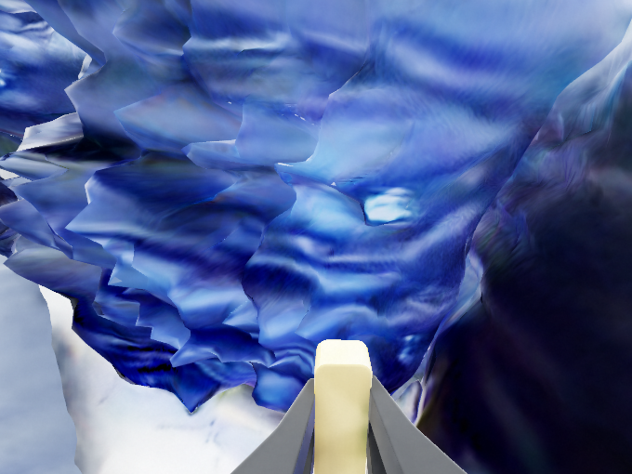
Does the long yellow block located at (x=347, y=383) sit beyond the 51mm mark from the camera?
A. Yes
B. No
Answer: A
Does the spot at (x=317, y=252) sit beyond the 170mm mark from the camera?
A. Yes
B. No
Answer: A
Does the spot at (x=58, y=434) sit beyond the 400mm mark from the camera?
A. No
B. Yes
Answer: A
